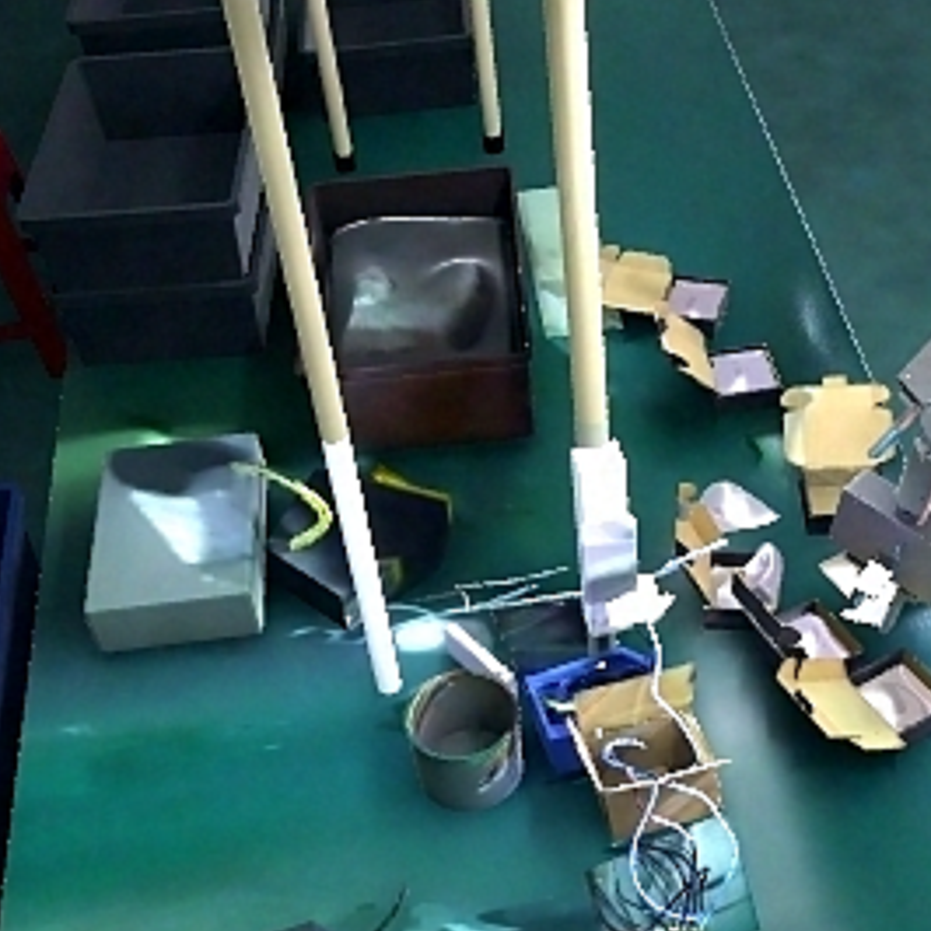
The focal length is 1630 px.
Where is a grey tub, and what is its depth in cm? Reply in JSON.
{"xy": [474, 719], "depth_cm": 190.5}
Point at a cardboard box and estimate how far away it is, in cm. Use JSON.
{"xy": [782, 645], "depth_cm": 183.3}
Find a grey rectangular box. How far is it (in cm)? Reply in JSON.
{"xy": [148, 516], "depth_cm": 209.1}
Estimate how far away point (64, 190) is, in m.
2.416
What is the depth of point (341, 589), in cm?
200.4
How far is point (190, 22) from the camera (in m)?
2.637
